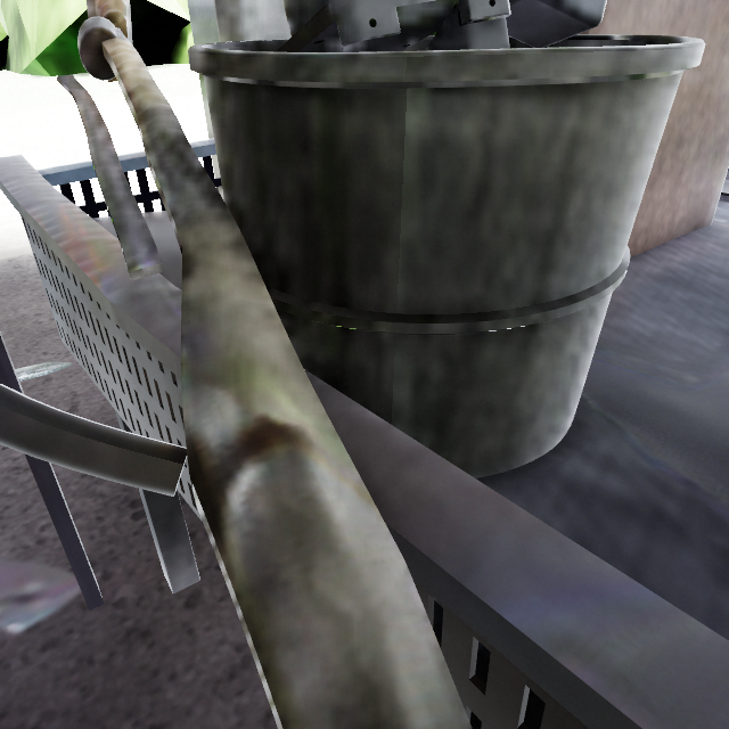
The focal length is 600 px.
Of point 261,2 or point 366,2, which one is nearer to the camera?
point 366,2

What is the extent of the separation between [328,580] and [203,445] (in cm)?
4.5

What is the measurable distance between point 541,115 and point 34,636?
34.86 inches

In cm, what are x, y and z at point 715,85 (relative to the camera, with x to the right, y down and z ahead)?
(31.5, -25.0, 53.7)

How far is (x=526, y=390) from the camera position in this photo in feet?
0.766

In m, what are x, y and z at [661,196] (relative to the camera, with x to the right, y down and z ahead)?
(0.274, -0.155, 0.553)

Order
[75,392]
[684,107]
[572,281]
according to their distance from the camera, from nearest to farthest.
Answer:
1. [572,281]
2. [684,107]
3. [75,392]

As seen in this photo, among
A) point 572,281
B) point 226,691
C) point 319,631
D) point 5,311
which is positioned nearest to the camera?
point 319,631

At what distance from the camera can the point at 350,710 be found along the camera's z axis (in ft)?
0.315

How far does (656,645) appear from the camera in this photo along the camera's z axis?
12.1 cm

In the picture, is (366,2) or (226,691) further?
(226,691)

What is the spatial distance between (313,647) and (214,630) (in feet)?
2.513

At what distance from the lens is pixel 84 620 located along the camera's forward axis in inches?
31.57

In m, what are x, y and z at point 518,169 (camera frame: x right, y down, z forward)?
(0.046, -0.059, 0.180)

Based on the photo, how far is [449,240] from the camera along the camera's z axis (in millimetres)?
191

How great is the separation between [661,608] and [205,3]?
3.129ft

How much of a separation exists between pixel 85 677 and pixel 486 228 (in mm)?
787

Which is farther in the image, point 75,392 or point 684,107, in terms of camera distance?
point 75,392

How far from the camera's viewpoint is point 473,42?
20.5 centimetres

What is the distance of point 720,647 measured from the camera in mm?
121

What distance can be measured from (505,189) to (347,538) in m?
0.118

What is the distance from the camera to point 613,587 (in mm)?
133

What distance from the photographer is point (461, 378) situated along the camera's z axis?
0.221m
